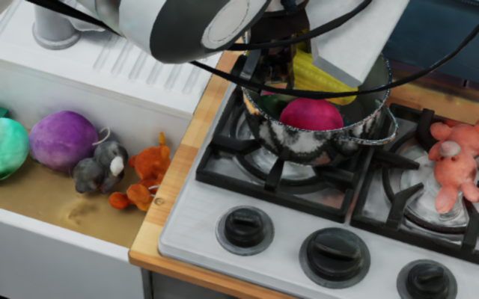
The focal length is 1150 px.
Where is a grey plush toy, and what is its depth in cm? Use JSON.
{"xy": [108, 152], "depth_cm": 112.0}
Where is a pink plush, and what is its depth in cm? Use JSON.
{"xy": [455, 146], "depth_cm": 98.8}
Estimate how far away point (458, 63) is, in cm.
102.8
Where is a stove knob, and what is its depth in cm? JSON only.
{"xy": [328, 257], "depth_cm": 95.4}
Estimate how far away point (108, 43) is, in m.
1.13
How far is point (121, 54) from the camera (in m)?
1.12
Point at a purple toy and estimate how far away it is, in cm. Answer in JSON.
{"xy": [63, 151], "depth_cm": 111.8}
